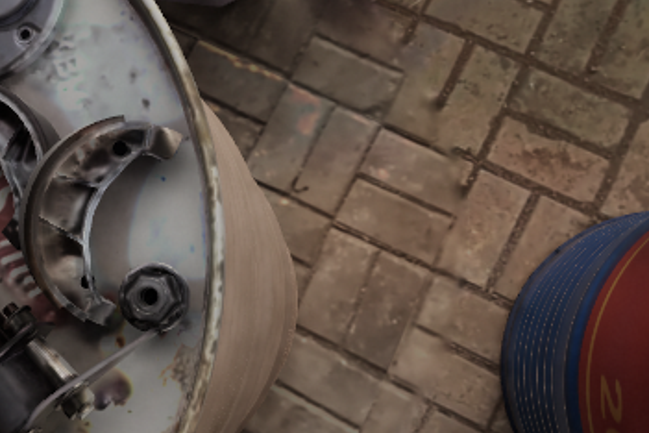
As far as I can tell, the hex nut is 0.33 m from the camera.
The breadth of the hex nut is about 0.04 m.
